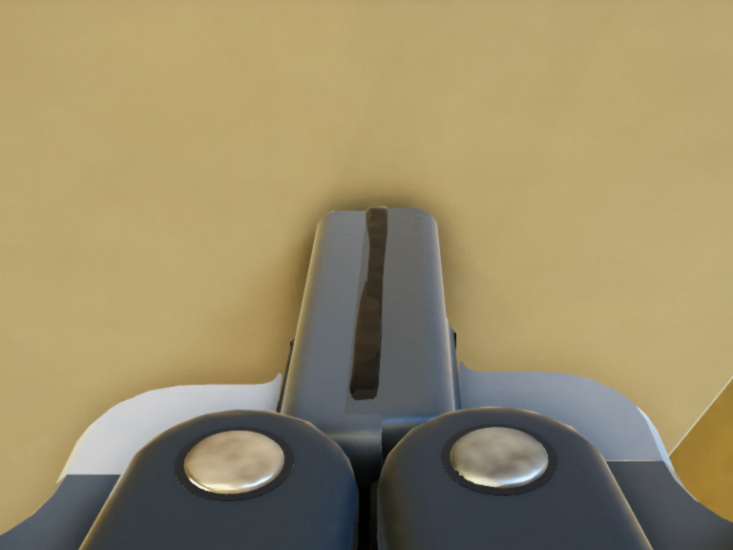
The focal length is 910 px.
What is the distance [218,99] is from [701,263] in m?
0.05

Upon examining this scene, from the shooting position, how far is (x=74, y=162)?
0.08 m

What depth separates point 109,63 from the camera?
0.250ft

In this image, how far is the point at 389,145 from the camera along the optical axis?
8.4 centimetres

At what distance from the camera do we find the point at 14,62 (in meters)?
0.07

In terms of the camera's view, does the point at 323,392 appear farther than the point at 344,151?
No

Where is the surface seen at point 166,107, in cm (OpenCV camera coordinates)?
(-1.7, -1.4, 7.9)

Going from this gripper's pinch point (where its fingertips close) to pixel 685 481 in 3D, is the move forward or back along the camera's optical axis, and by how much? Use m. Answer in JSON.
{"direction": "forward", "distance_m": 0.204}

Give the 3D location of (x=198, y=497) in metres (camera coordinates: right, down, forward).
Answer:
(-0.008, 0.010, 0.042)

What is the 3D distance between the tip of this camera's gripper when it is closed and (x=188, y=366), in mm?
20

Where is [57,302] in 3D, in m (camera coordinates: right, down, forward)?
(-0.029, 0.003, 0.086)

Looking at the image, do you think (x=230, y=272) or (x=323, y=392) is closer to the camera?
(x=323, y=392)

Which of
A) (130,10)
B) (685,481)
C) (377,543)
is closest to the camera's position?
(377,543)

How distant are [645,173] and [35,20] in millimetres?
58

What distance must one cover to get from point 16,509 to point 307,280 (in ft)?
0.16

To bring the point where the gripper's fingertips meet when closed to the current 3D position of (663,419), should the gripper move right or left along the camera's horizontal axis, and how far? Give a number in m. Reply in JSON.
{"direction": "right", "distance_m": 0.034}

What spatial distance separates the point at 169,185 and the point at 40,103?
1.3 cm

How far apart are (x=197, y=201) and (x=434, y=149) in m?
0.02

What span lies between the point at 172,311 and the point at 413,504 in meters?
0.05

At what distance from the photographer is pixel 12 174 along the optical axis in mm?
79

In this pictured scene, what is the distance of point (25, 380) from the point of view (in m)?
0.09

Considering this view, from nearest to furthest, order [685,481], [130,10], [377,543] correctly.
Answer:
[377,543]
[130,10]
[685,481]

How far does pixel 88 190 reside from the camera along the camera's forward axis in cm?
8.1

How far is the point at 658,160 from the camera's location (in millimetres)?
90

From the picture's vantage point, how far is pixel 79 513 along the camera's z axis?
0.05m

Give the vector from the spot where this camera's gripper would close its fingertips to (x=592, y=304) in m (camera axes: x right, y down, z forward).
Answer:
(0.023, 0.000, 0.007)

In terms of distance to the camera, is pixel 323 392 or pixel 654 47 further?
pixel 654 47
